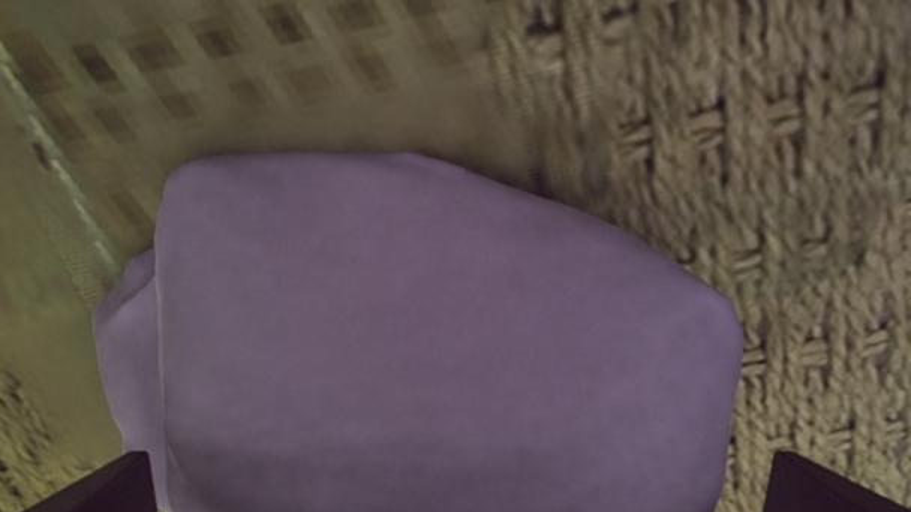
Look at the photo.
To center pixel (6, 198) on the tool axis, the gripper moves 73 mm to the left and 42 mm up.
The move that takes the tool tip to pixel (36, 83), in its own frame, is 63 mm to the left, 62 mm up and 15 mm forward.
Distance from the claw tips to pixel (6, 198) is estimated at 86 mm.
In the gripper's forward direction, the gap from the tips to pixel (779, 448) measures 31 mm.
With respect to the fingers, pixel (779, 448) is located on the right.
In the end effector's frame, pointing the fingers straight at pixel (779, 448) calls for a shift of 65 mm to the right and 16 mm down.
